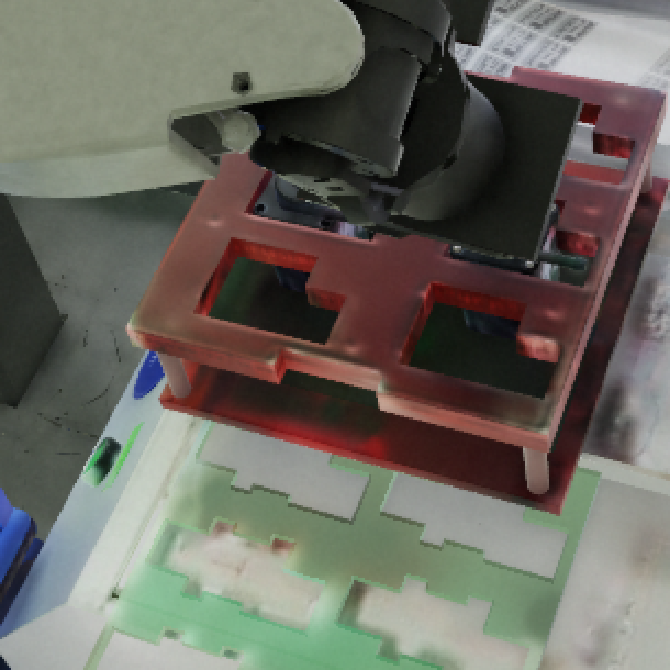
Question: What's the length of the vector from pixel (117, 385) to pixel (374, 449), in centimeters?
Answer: 95.0 cm

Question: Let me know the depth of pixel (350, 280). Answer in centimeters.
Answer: 76.1 cm

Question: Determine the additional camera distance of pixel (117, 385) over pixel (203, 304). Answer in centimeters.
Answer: 92.9 cm

